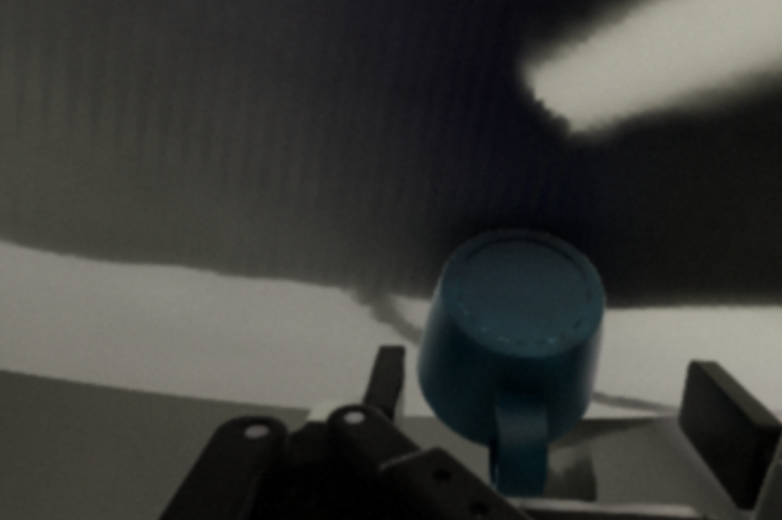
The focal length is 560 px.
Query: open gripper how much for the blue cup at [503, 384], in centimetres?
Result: 5.2
